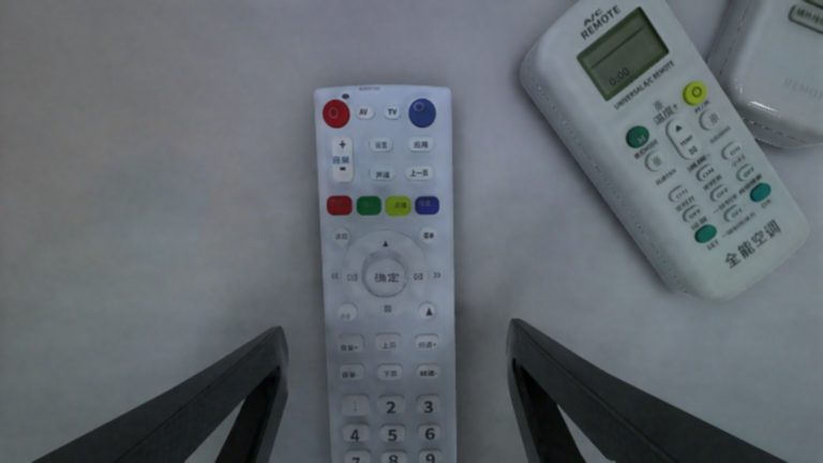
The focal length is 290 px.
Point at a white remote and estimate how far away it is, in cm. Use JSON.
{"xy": [690, 175], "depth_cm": 10.7}
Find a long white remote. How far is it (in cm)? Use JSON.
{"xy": [374, 263], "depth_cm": 10.5}
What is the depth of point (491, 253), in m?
0.129
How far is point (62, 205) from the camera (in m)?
0.122
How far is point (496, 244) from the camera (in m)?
0.129
